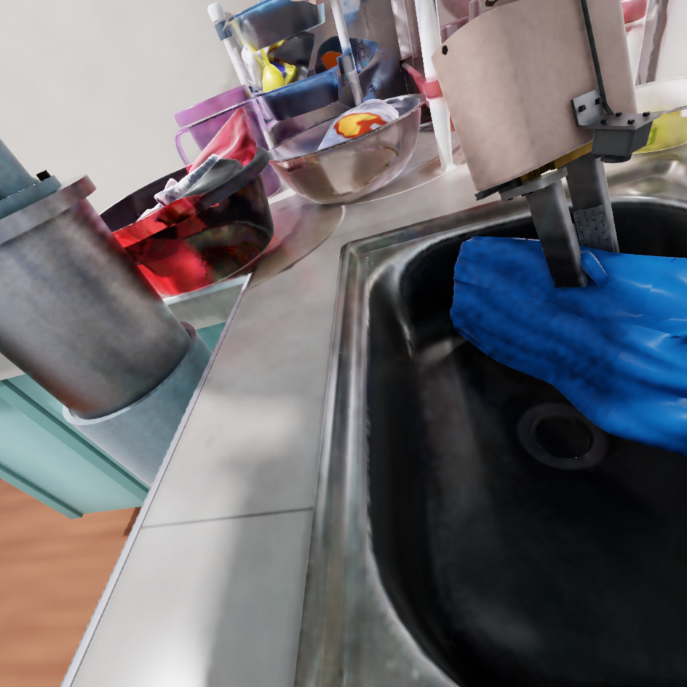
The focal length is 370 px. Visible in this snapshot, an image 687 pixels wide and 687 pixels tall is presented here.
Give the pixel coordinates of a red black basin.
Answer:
(175,268)

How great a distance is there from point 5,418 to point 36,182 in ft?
2.47

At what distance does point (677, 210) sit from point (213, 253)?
52.7cm

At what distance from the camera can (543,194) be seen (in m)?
0.28

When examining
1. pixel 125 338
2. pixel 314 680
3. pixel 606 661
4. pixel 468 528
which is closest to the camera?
pixel 314 680

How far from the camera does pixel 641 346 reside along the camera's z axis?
256 millimetres

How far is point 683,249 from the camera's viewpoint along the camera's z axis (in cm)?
36.8

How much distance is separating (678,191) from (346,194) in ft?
1.38

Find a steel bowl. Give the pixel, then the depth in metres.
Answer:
(292, 162), 0.565 metres

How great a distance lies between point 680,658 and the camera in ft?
0.75

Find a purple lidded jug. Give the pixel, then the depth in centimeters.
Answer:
[224, 103], 67.0 centimeters

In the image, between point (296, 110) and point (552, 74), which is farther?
point (296, 110)

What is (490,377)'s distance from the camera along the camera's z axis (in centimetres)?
43.0

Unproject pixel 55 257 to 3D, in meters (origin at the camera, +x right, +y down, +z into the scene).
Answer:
(-0.252, -0.075, 0.317)

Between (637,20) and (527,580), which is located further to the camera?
(637,20)

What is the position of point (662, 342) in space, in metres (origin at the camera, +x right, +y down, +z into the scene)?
(0.211, -0.001, 0.248)

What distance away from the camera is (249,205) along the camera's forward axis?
0.52 m

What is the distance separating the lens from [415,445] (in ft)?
1.26

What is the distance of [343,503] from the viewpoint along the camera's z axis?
0.23 metres

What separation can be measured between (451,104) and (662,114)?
1.013 ft
